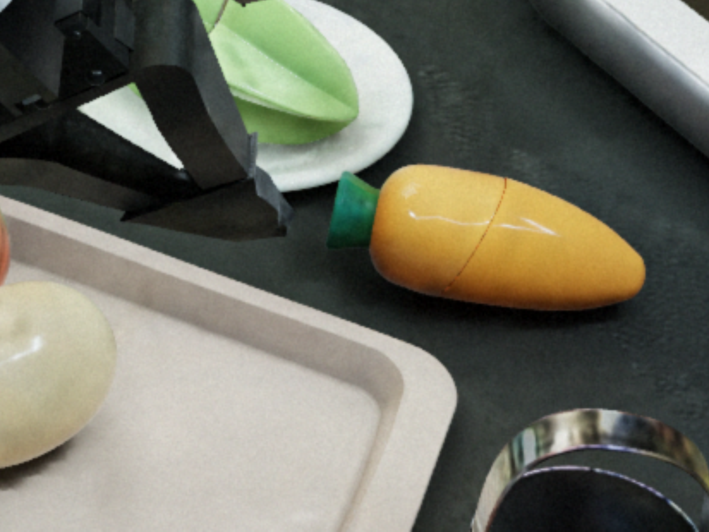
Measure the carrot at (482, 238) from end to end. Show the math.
True span: about 8.4 cm
Opposite edges: (333, 210), (645, 269)
Span in pixels = sqrt((645 - 333)^2 + (269 - 210)^2) = 318 px
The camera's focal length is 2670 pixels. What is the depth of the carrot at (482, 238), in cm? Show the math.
Depth = focal length * true span / span in pixels = 2670 * 8.4 / 318 = 70.5 cm
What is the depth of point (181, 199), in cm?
52.2
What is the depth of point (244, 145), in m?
0.518
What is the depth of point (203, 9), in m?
0.767
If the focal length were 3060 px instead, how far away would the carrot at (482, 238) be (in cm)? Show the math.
Depth = focal length * true span / span in pixels = 3060 * 8.4 / 318 = 80.8 cm
